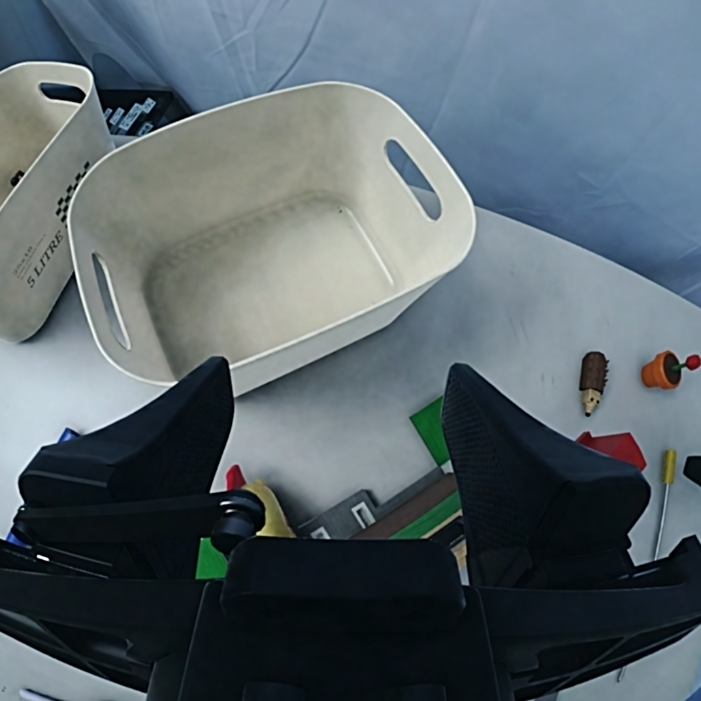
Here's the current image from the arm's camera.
how far away is the tulip pot at pixel (x=665, y=375) from the hedgehog at pixel (x=590, y=374)
A) 2.9 cm B) 1.5 cm C) 5.6 cm D) 10.7 cm
D
Find the distance between the hedgehog at pixel (x=590, y=374) and the camera.
A) 74.6 cm B) 38.6 cm C) 10.4 cm D) 20.0 cm
B
How far from the camera would you say pixel (x=521, y=392) is?
A) 22.6 cm B) 38.4 cm
B
What is the distance between the camera and pixel (x=55, y=202)?
A) 7.7 cm B) 14.1 cm C) 25.9 cm D) 4.2 cm
C
I'm trying to figure out how much farther back pixel (x=383, y=132) is than pixel (x=280, y=632). Any idea?
A) 26.3 cm B) 15.2 cm C) 8.8 cm
A
Say the depth of pixel (x=183, y=166).
A) 55.5 cm B) 27.3 cm
B
From this vantage point, how far off is the tulip pot at pixel (x=665, y=375)?
A) 37.4 cm B) 5.5 cm C) 19.7 cm D) 10.4 cm
A
When you look at this photo, can you tell me which of the two, pixel (x=391, y=529) or pixel (x=190, y=610), is positioned farther away from the camera that took it?
A) pixel (x=391, y=529) B) pixel (x=190, y=610)
A
